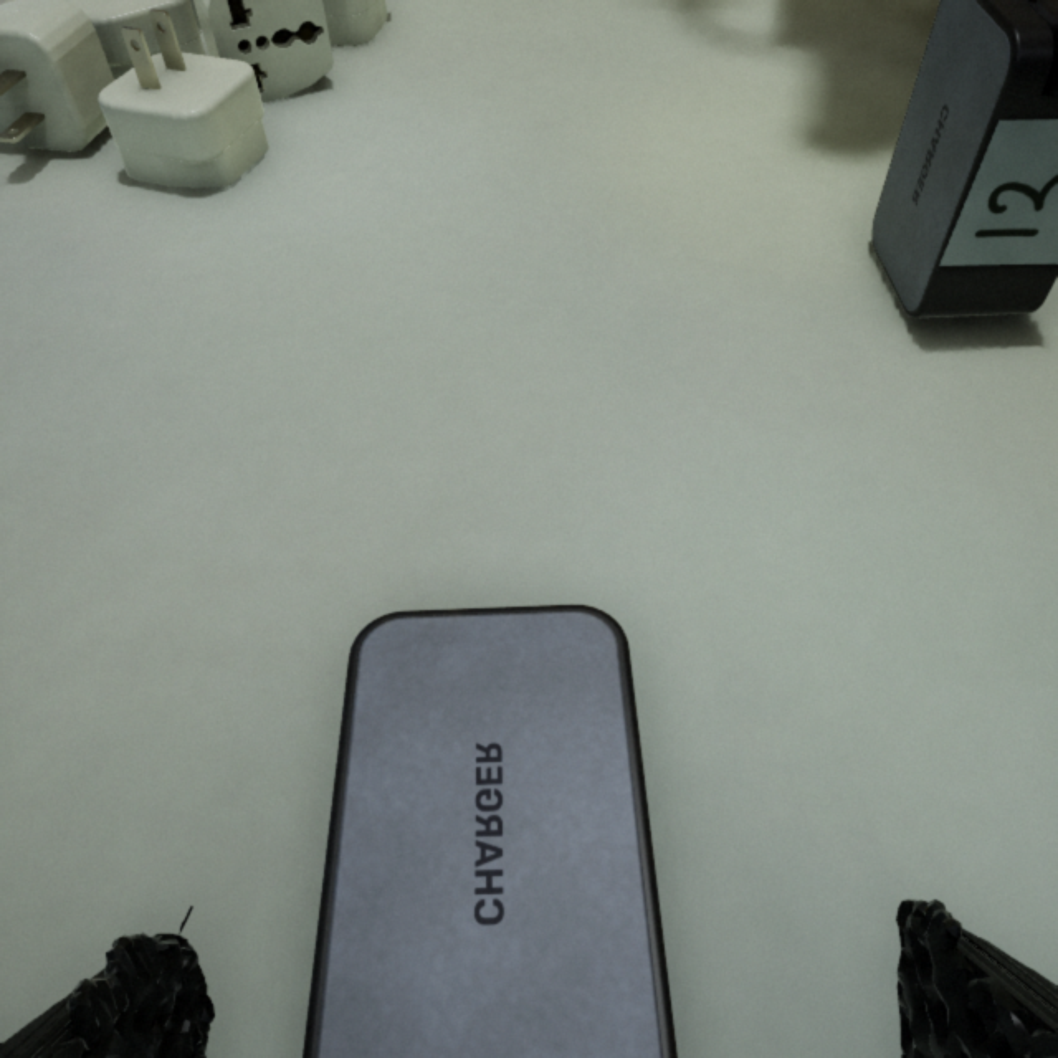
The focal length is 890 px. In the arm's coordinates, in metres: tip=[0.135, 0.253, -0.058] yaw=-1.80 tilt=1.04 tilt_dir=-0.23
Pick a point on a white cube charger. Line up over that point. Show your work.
White cube charger: pixel (172, 104)
Spot straight below the gripper: (545, 985)
Error right in the image: about -0.096 m
Error up in the image: about 0.228 m
Image right, in the arm's axes = (cos(yaw), sin(yaw)) = (cos(-1.80), sin(-1.80)) = (-0.227, -0.974)
Image up, in the arm's axes = (-sin(yaw), cos(yaw)) = (0.974, -0.227)
Move = error right * image right + error up * image up = -0.096 * (-0.227, -0.974) + 0.228 * (0.974, -0.227) = (0.244, 0.042) m
Goal = tip + move = (0.135, 0.253) + (0.244, 0.042) = (0.379, 0.295) m
Distance to move = sqrt(0.244^2 + 0.042^2) = 0.248 m
Lined up before moving (within 0.02 m)? 0.248 >= 0.02, so no
